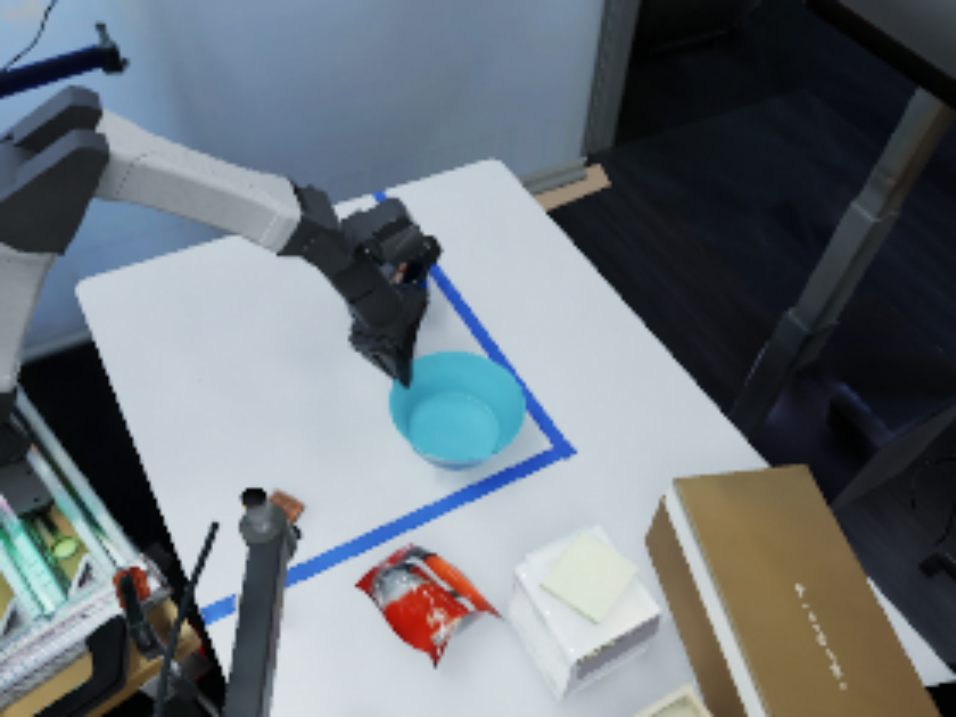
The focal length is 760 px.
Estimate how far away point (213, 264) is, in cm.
121.0
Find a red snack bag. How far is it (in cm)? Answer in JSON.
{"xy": [425, 612], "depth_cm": 84.1}
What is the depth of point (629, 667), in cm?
90.3
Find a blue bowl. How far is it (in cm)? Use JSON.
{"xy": [472, 394], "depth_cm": 105.3}
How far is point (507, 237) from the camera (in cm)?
131.3
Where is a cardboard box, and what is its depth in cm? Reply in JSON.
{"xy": [766, 684], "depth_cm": 75.3}
